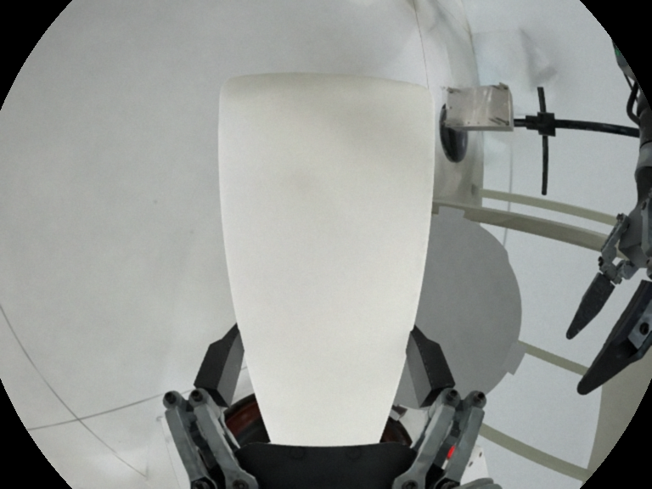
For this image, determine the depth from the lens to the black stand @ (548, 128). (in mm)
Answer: 296 mm.
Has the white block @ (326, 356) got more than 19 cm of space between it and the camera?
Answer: No.
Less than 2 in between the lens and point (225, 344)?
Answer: No.
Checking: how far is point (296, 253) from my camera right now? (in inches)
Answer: 4.2 in.
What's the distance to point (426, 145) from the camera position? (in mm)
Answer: 92 mm.
